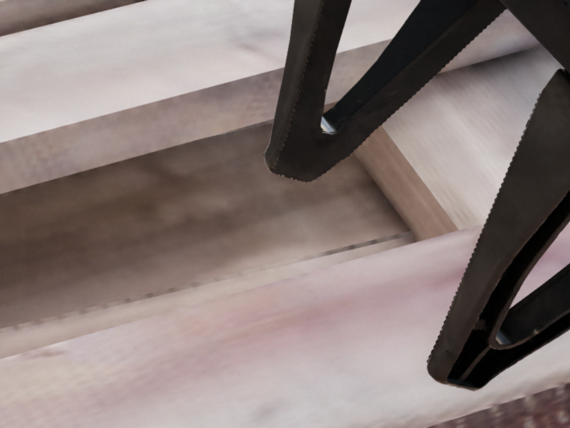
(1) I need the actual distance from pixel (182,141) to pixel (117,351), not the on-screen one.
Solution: The Euclidean distance from pixel (182,141) to pixel (117,351) measures 4.0 inches.
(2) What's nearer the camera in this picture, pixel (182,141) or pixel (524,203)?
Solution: Measured from the camera, the closer of pixel (182,141) and pixel (524,203) is pixel (524,203).
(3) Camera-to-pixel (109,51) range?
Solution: Along the camera's viewing axis, pixel (109,51) is 25.9 inches out.
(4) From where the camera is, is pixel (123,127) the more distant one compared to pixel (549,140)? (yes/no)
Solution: yes
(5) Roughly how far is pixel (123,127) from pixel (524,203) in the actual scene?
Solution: Going straight from pixel (123,127) to pixel (524,203) covers 6.7 inches.
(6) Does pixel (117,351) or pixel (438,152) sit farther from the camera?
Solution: In terms of distance to the camera, between pixel (117,351) and pixel (438,152) the larger belongs to pixel (438,152).
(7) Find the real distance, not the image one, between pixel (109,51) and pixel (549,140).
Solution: The segment joining pixel (109,51) and pixel (549,140) has a length of 7.7 inches.
